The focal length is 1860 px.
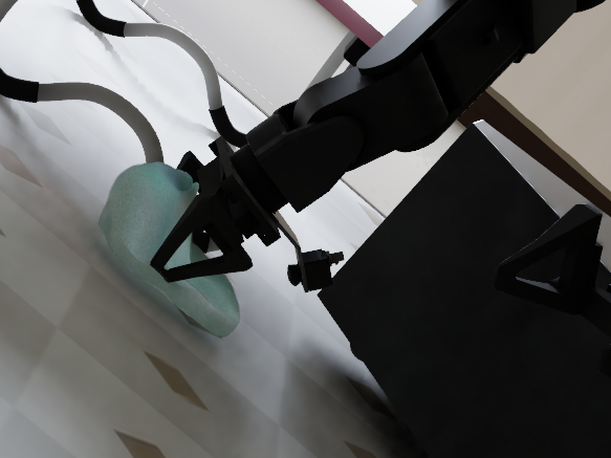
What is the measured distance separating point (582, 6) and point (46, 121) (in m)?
0.477

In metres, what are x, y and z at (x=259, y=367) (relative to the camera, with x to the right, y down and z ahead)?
(-0.037, 0.111, 1.497)

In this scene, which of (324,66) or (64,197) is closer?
(64,197)

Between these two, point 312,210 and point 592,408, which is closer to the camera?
point 592,408

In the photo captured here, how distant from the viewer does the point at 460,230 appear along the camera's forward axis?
1579 mm

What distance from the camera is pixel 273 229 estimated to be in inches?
55.81

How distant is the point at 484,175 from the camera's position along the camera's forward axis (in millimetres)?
1587

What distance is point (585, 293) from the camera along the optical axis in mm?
1133

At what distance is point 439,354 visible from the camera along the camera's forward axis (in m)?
1.534

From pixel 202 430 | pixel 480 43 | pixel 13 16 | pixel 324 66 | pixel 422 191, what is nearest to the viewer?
pixel 202 430

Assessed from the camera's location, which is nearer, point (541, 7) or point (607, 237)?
point (541, 7)

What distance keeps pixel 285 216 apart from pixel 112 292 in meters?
0.682

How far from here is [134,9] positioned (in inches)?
90.75

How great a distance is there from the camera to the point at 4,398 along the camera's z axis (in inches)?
41.80

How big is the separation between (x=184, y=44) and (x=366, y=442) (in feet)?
2.299

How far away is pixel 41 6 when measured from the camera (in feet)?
6.590

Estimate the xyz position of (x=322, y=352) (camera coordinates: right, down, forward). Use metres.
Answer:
(0.015, 0.112, 1.680)

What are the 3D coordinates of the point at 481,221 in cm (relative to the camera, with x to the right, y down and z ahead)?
(14.8, -0.6, 156.7)

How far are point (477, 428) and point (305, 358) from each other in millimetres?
206

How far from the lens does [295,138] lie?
1408 mm

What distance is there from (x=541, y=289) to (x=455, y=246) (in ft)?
1.530

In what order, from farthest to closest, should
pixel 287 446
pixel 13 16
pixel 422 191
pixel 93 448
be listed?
pixel 13 16 → pixel 422 191 → pixel 287 446 → pixel 93 448

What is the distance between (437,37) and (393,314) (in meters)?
0.270
